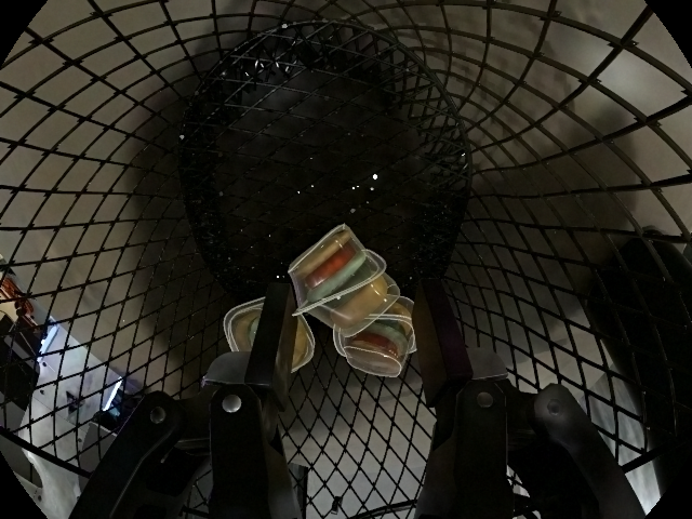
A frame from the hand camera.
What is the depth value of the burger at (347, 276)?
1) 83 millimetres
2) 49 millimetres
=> 1
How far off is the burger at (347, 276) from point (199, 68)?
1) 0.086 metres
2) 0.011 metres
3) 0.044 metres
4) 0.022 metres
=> 1
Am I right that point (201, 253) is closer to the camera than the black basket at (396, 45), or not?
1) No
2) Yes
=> 1
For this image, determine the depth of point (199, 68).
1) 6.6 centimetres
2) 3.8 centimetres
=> 1
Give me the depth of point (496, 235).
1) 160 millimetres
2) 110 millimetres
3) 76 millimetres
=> 2
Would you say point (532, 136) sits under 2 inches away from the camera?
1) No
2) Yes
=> 1
